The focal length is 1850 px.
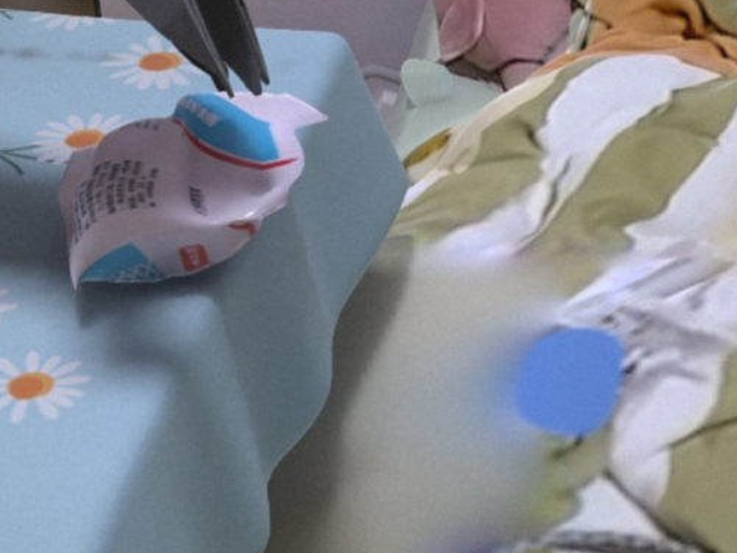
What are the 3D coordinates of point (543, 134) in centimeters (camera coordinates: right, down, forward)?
(11.8, -9.6, 124.9)

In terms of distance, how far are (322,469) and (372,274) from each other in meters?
0.184

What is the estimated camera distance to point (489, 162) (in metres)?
1.245

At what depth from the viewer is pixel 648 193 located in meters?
1.186

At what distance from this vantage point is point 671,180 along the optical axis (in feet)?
3.898

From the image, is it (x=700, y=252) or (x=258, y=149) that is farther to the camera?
(x=700, y=252)

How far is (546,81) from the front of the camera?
1.301 meters

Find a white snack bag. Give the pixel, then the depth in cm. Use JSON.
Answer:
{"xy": [250, 161], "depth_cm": 86.3}

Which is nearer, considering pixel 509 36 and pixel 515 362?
pixel 515 362

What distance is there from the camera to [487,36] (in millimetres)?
1466

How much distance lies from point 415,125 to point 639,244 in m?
0.338

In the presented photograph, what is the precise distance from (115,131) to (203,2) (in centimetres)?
7.4

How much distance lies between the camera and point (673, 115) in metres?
1.247

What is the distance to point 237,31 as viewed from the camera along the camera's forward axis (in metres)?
0.812

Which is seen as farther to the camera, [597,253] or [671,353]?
[597,253]

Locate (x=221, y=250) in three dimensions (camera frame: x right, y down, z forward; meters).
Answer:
(-0.066, -0.012, 0.832)

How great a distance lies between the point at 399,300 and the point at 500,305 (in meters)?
0.064

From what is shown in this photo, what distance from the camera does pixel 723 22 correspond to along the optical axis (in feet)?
4.545
